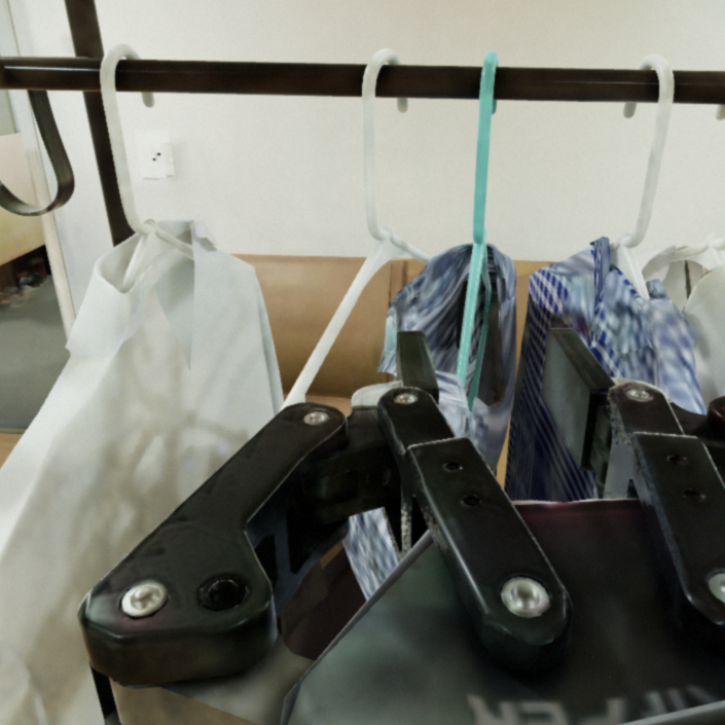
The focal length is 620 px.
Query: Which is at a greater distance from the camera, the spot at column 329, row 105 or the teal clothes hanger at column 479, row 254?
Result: spot at column 329, row 105
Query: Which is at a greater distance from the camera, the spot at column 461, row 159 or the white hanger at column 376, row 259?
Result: spot at column 461, row 159
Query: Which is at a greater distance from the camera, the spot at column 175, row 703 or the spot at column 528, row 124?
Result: spot at column 528, row 124
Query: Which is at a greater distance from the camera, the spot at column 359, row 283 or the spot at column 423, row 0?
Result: spot at column 423, row 0
